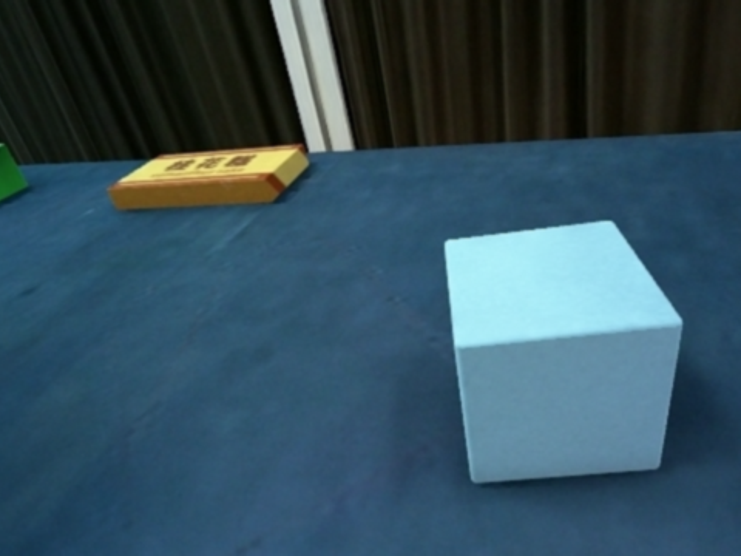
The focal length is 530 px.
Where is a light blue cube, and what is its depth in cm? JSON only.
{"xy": [565, 311], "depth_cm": 12.3}
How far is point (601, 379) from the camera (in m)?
0.124
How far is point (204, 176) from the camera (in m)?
0.354
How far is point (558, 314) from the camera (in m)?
0.123
